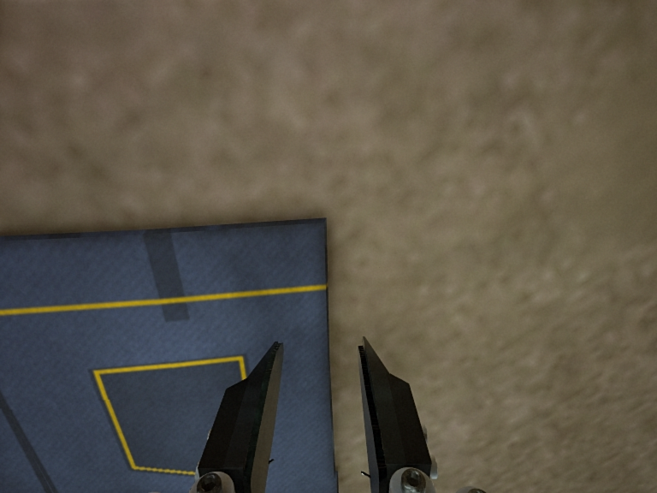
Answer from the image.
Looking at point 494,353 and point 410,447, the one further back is point 494,353.
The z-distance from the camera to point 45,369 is 146 millimeters.
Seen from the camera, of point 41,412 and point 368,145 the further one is point 41,412.
